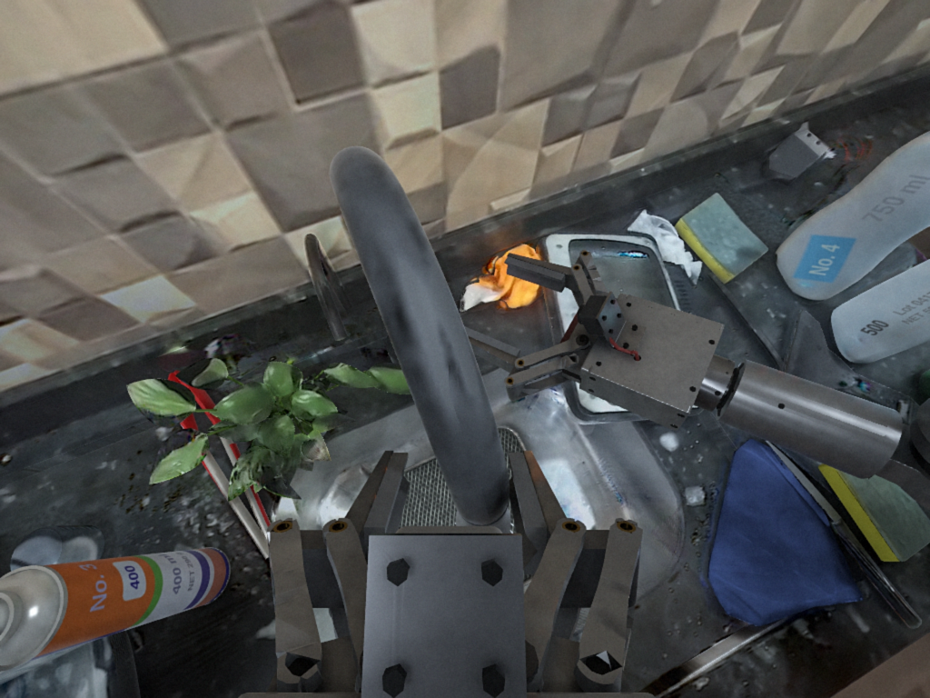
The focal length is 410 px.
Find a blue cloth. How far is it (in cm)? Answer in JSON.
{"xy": [759, 540], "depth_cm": 44.9}
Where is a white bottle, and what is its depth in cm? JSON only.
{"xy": [819, 264], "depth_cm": 52.3}
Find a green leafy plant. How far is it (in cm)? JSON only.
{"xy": [277, 421], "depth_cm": 39.9}
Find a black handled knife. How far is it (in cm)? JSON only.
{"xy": [900, 605], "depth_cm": 41.6}
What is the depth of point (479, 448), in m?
0.151
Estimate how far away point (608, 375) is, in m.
0.312
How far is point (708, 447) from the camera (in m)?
0.511
